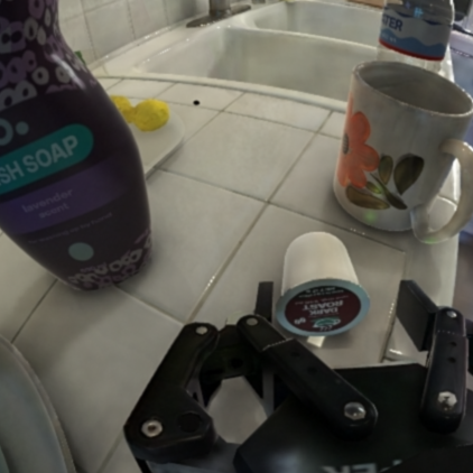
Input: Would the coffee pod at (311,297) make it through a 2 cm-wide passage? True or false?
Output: false
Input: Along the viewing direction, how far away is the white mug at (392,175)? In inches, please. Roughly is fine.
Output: 7 in
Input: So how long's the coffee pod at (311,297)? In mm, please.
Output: 59 mm
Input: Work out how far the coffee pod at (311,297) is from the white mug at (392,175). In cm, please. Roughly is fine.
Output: 9 cm
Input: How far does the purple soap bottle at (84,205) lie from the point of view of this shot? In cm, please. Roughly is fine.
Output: 14 cm
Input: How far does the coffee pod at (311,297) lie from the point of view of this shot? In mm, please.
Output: 153 mm
